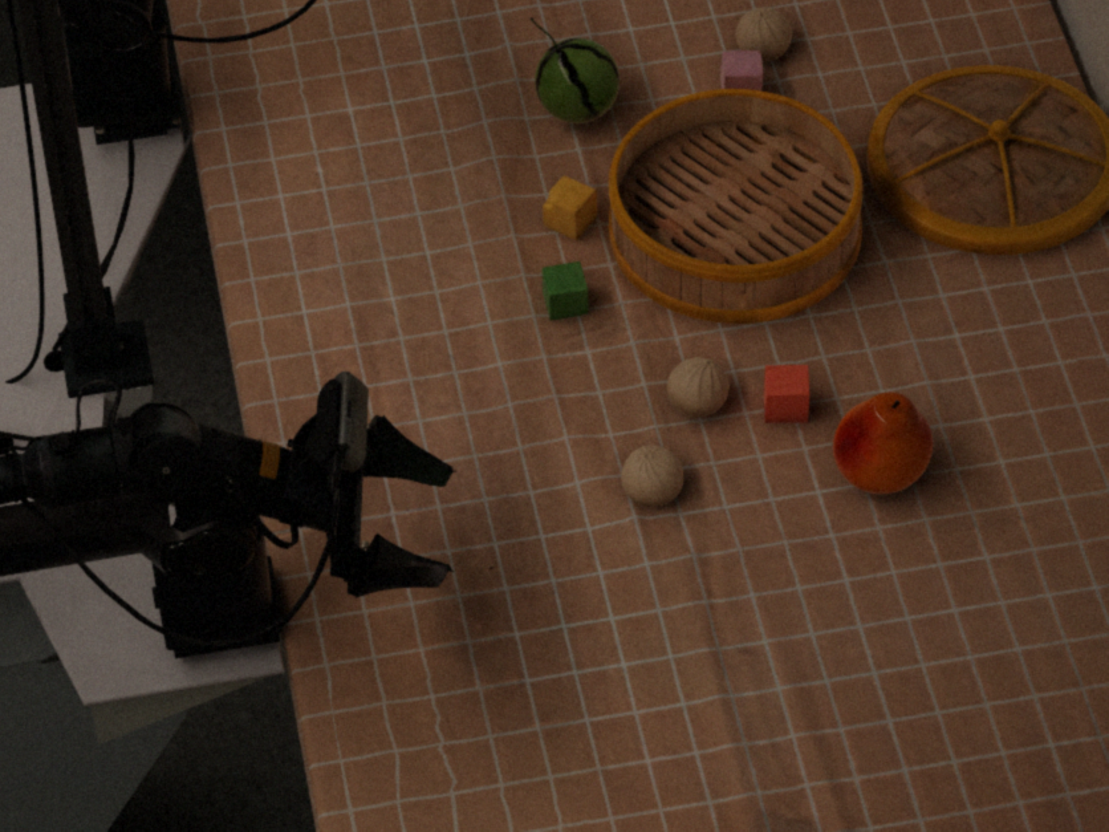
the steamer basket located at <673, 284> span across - 0.22 m.
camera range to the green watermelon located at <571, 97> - 3.32 m.
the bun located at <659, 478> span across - 0.05 m.
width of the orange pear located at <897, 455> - 0.08 m.
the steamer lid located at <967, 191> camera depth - 3.26 m.
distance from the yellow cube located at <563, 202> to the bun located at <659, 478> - 0.32 m.
